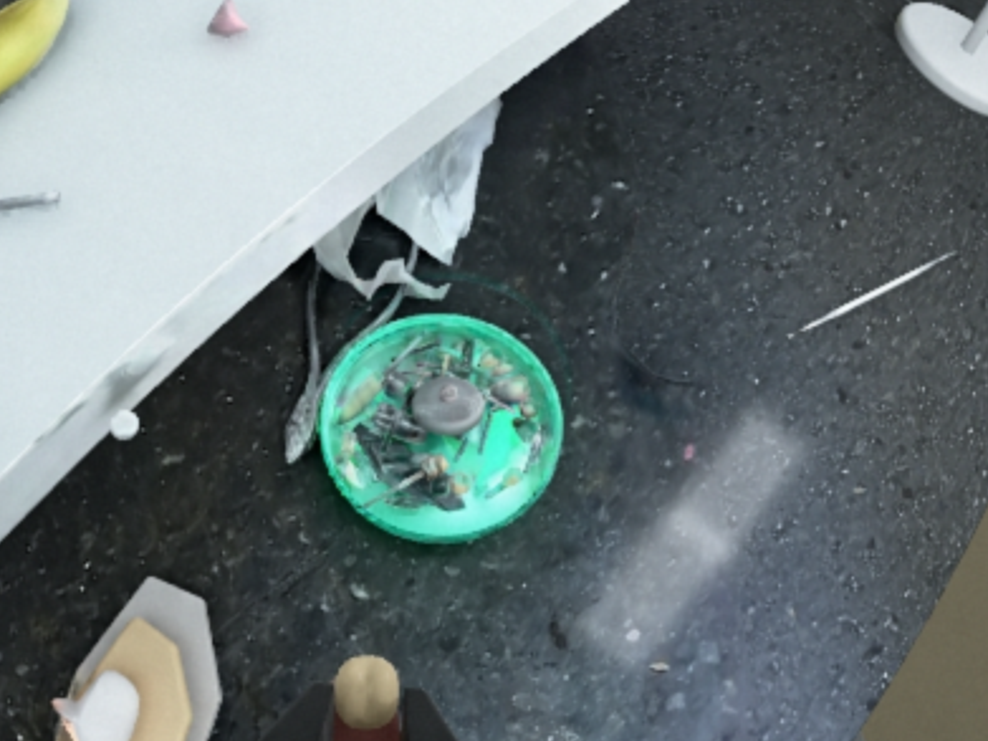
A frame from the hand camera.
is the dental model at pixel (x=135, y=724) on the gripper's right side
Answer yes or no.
no

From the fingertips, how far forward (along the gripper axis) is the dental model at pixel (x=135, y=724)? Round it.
approximately 6 in

